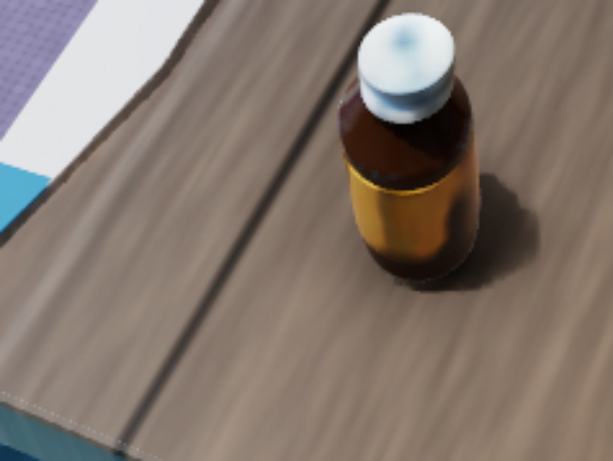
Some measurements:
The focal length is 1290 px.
<question>What is the distance between the camera and the surface at x=410, y=19?
[A] 23cm
[B] 44cm</question>
<answer>A</answer>
<question>Which is nearer in depth, the surface at x=413, y=251 or the surface at x=55, y=42?
[A] the surface at x=55, y=42
[B] the surface at x=413, y=251</question>
<answer>B</answer>
<question>Distance, the amber bottle at x=405, y=197 to the surface at x=410, y=19?
[A] 9cm
[B] 3cm
[C] 5cm</question>
<answer>B</answer>
<question>From where the camera stands, is the surface at x=42, y=119 or the surface at x=439, y=199 closer?
[A] the surface at x=439, y=199
[B] the surface at x=42, y=119</question>
<answer>A</answer>
<question>What is the distance between the camera and the amber bottle at x=405, y=197?
[A] 42cm
[B] 13cm
[C] 23cm
[D] 74cm</question>
<answer>C</answer>
<question>Give me the range from the camera to the surface at x=359, y=104.
[A] 84cm
[B] 23cm
[C] 44cm</question>
<answer>B</answer>
